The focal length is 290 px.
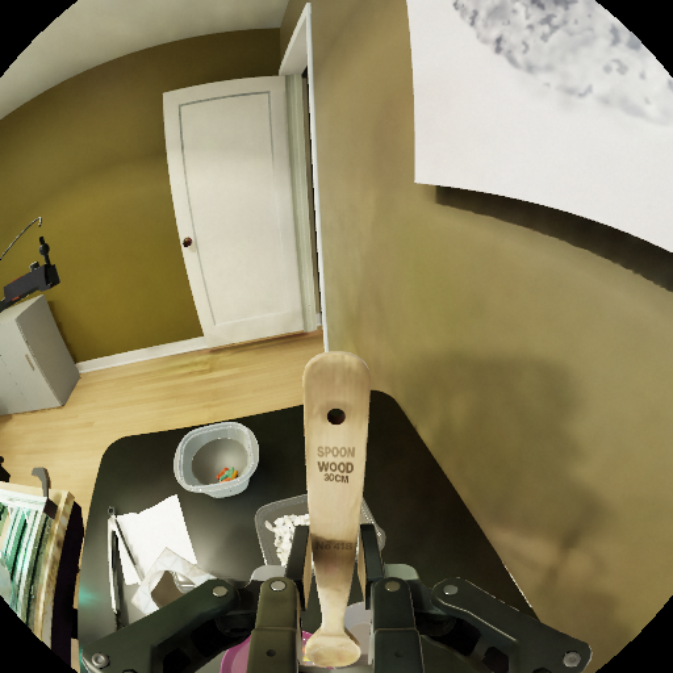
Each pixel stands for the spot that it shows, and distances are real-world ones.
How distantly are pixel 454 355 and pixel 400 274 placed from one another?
0.223m

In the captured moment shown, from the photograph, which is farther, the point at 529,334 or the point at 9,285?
the point at 9,285

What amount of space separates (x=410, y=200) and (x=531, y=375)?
37.1 cm

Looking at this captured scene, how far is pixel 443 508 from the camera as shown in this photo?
46.5cm

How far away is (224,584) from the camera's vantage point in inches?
2.63

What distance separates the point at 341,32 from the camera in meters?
0.516

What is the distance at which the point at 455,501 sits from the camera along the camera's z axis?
0.474 m

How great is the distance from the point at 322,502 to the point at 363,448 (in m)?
0.030

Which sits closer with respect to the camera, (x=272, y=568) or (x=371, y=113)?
(x=272, y=568)

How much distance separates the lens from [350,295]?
975mm

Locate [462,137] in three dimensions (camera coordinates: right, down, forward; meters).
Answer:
(0.152, -0.241, 0.274)

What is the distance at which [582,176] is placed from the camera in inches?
6.02

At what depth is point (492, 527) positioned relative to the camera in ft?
1.279

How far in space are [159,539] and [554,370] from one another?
0.699 meters

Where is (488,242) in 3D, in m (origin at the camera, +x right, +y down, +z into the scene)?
(0.201, -0.124, 0.337)

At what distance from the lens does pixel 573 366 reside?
0.239 meters

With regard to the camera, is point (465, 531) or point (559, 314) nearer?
point (559, 314)
